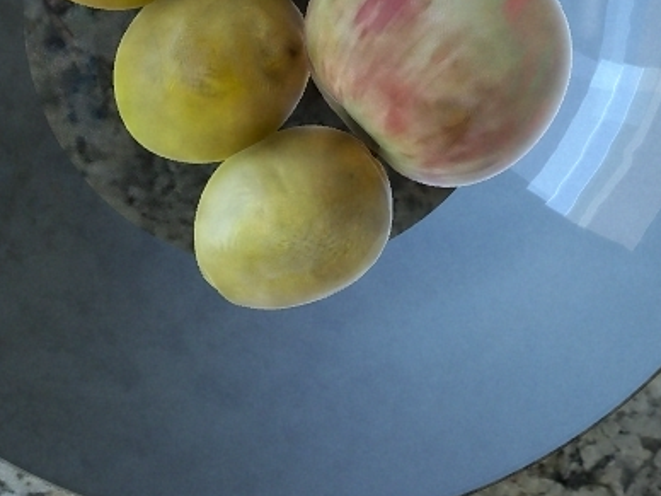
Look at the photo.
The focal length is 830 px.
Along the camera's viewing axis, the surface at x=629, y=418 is 0.358 metres out.
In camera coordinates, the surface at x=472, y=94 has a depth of 0.228 metres.
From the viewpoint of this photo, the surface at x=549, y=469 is 0.361 metres away.
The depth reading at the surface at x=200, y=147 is 0.263 metres.
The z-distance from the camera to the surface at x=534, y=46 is 0.230 metres.
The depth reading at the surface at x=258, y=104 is 0.257 metres.
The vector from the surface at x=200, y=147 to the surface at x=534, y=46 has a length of 0.106 metres.
